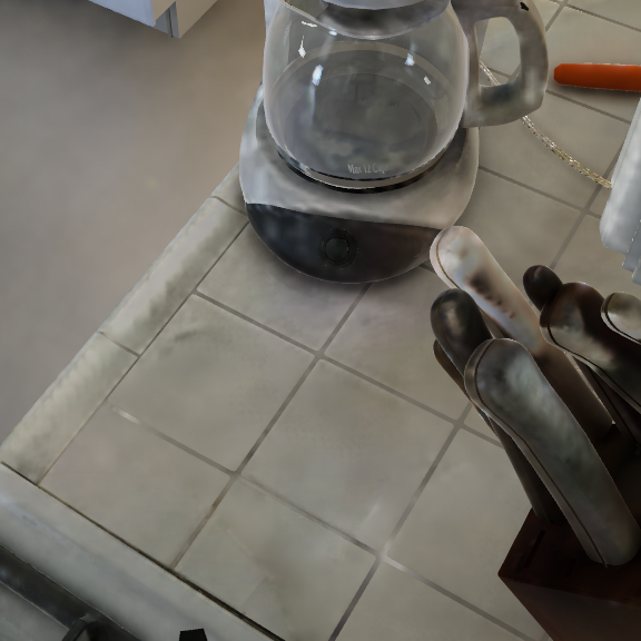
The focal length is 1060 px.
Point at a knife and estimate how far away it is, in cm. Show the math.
Pixel: (578, 490)
Endpoints: (533, 468), (584, 430)
Apparent size = √((584 - 533)² + (468 - 430)²) = 64 px
True size ≈ 2.7 cm
Distance = focal length × true size / apparent size = 1060 × 2.7 / 64 = 44.7 cm
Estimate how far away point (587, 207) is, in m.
0.84
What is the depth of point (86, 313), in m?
1.92
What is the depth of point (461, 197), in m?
0.81
